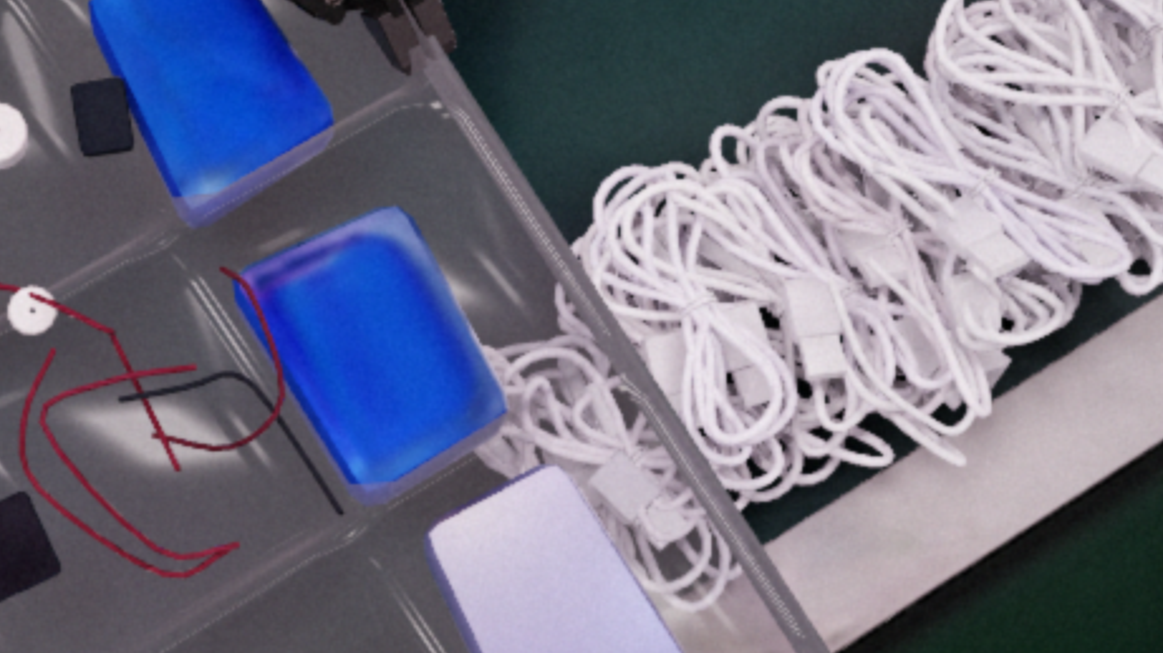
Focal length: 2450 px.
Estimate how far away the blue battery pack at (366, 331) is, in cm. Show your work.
True size ≈ 7.2 cm
Edges: (315, 234), (433, 457)
Size in pixels = √((433 − 315)² + (457 − 234)²) = 252 px
Distance = focal length × true size ÷ size in pixels = 2450 × 7.2 ÷ 252 = 70.0 cm
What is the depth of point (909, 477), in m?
0.76
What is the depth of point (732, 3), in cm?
81.0
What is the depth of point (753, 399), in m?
0.73
